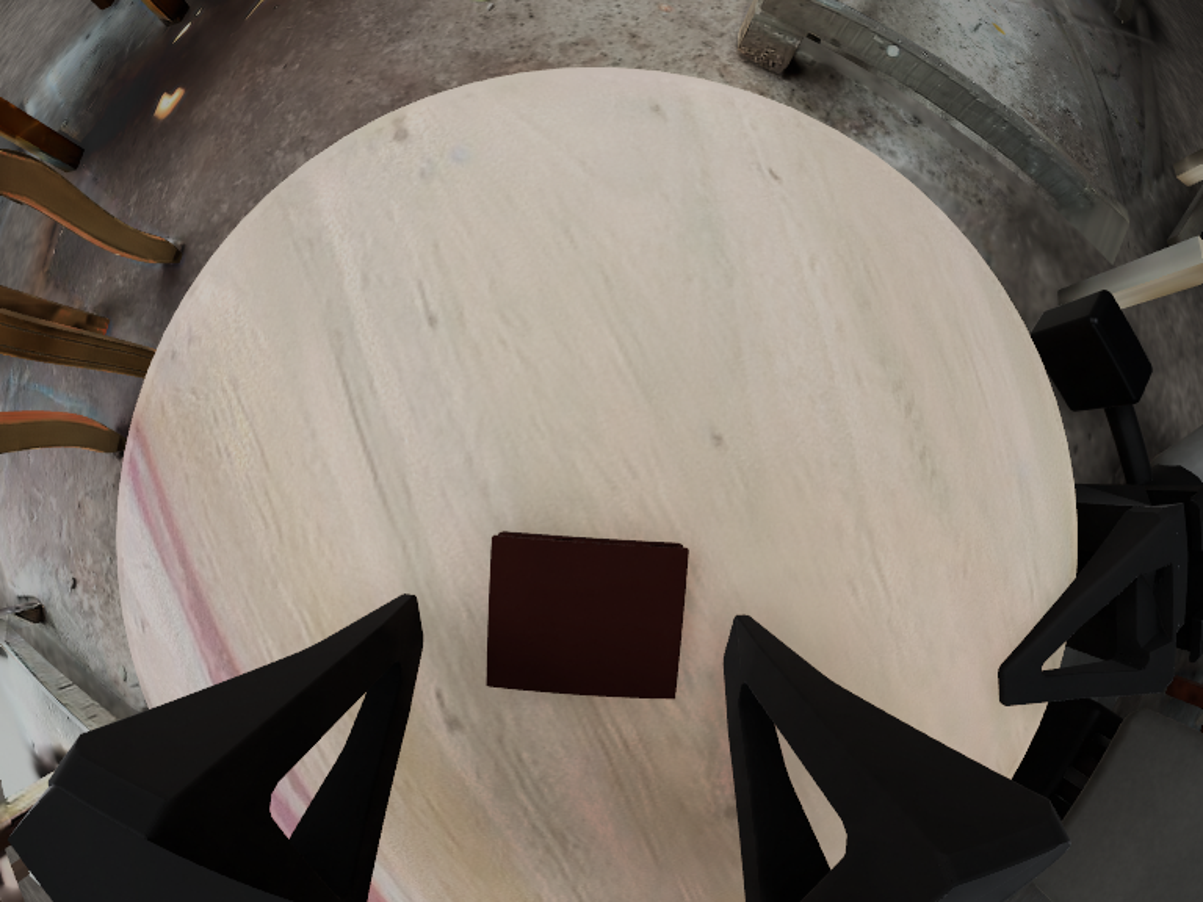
### What width must the gripper clear to close on the dark red square block? Measure in metres. Return JSON.
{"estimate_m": 0.044}

### Distance of the grey wooden sawhorse located at x=898, y=54 relative to the dark red square block located at x=542, y=605? Measure in metres. Return JSON.
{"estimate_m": 0.749}

### How far is the dark red square block from where the picture was taken? Measure in metres. Return JSON.
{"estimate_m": 0.119}

### Depth reading at the grey wooden sawhorse located at x=898, y=54? Measure in metres. Return JSON.
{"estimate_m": 0.489}

